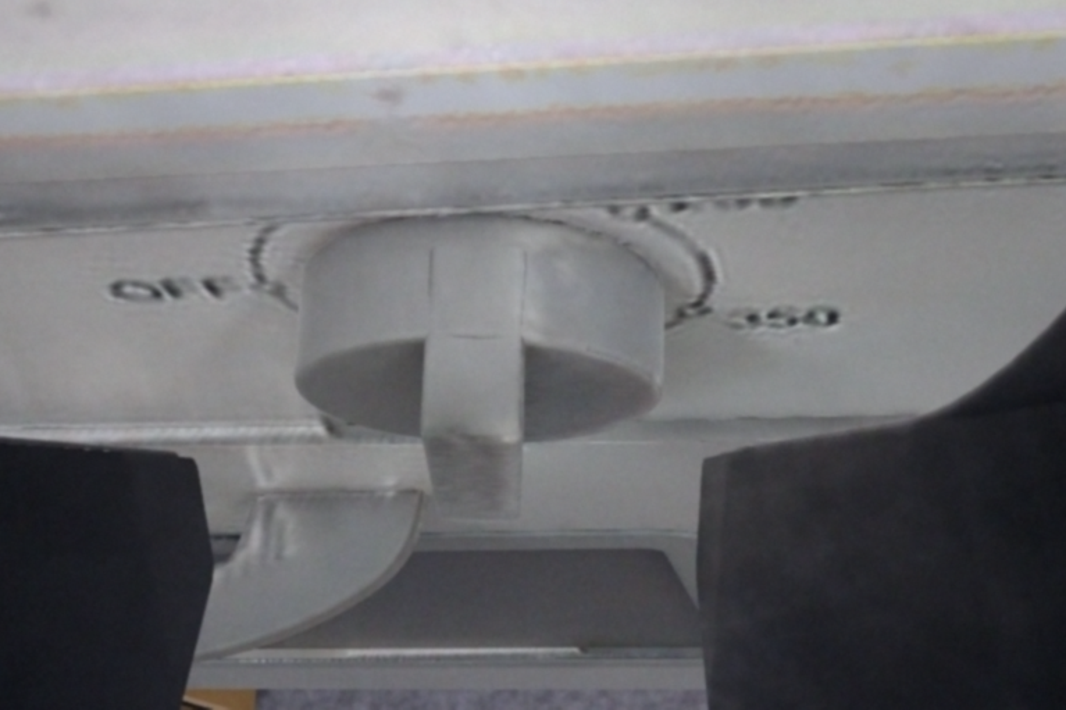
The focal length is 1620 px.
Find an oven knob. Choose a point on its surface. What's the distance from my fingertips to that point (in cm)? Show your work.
Where the fingertips would meet: pixel (452, 509), depth ~ 12.1 cm
Oven knob: pixel (549, 316), depth ~ 16.2 cm
Ahead = object depth - fingertip depth = 16.2 - 12.1 = 4.1 cm
Right of the fingertips ~ 0.7 cm
Down from the fingertips ~ -1.3 cm
Distance = sqrt(ahead**2 + right**2 + down**2) = sqrt(4.1**2 + 0.7**2 + (-1.3)**2) = 4.4 cm
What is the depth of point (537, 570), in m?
0.344
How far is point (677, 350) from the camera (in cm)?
20.6
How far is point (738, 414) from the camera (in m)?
0.232
